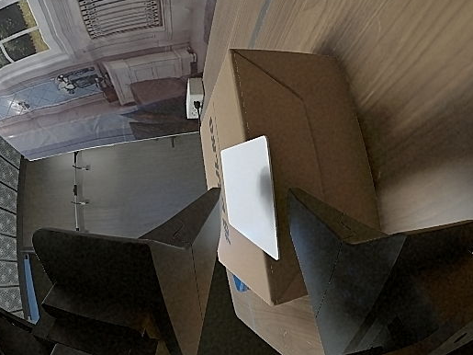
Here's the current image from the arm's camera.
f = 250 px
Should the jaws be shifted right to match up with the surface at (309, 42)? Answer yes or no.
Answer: yes
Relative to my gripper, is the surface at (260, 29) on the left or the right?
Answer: right
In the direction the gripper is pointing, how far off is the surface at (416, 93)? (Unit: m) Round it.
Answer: roughly 0.02 metres
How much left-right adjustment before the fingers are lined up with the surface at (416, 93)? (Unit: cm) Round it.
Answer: 9 centimetres right
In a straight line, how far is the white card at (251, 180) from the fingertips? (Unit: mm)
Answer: roughly 14 millimetres
